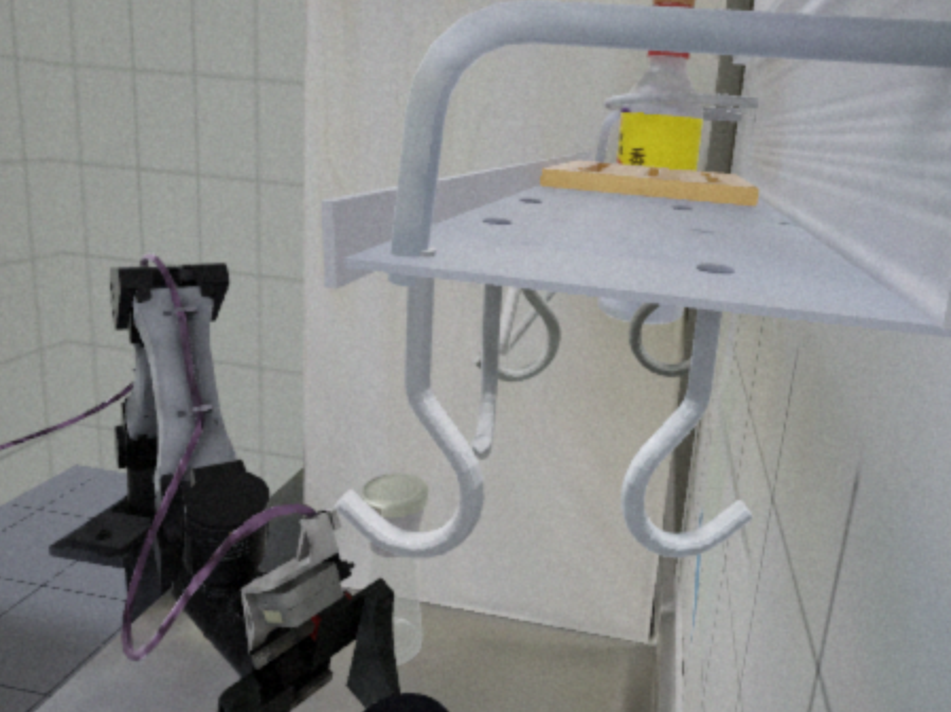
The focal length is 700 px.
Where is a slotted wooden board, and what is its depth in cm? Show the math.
Position in the image: (621, 181)
Edges: (542, 171), (757, 191)
Size in pixels = √((757 - 542)² + (191 - 171)²) = 216 px
Actual size ≈ 10.6 cm
Distance from the camera = focal length · actual size / size in pixels = 700 · 10.6 / 216 = 34.4 cm
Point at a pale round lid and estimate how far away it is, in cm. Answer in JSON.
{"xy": [411, 496], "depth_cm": 67.1}
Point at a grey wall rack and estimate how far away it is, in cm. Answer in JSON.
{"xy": [871, 189], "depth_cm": 18.3}
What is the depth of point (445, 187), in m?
0.211
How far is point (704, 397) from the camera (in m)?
0.172
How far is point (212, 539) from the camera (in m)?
0.494
